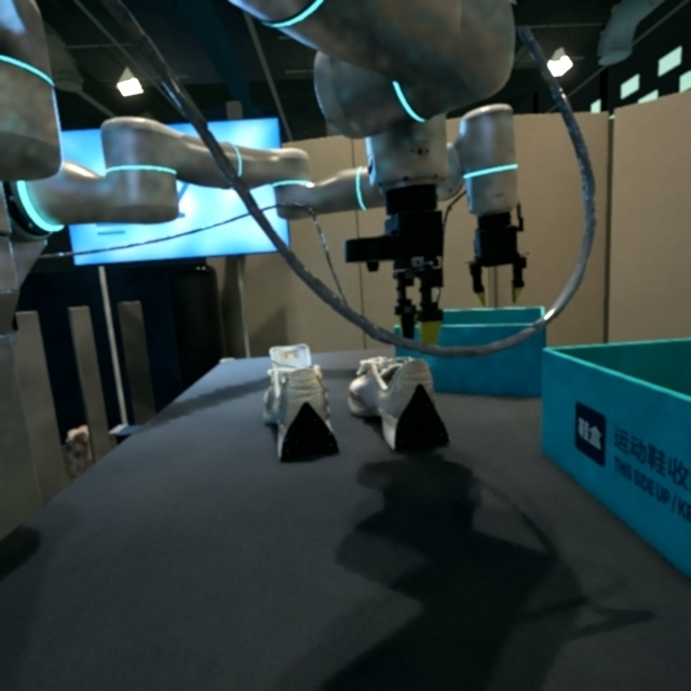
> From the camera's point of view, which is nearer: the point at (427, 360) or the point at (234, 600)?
The point at (234, 600)
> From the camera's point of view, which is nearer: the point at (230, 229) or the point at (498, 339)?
The point at (498, 339)
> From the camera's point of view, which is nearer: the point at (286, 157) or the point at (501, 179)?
The point at (501, 179)
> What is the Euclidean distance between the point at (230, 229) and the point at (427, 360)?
1743 millimeters
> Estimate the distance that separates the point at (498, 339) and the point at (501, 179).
309 millimeters
